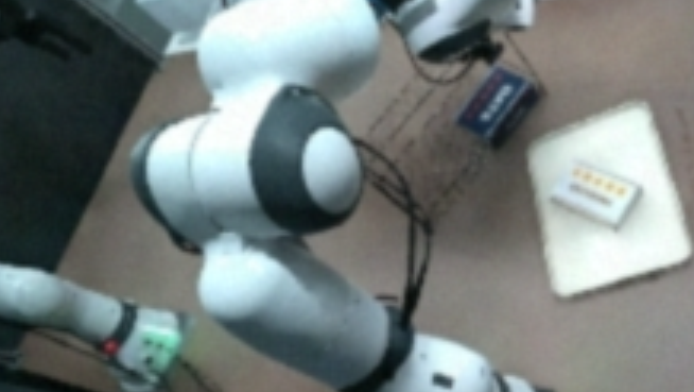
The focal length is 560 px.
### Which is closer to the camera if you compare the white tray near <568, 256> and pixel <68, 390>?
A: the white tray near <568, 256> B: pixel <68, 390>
A

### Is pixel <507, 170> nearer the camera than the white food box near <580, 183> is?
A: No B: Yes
A

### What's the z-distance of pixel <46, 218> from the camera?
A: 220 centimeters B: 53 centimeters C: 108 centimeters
A

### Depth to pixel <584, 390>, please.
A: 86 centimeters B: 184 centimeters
A

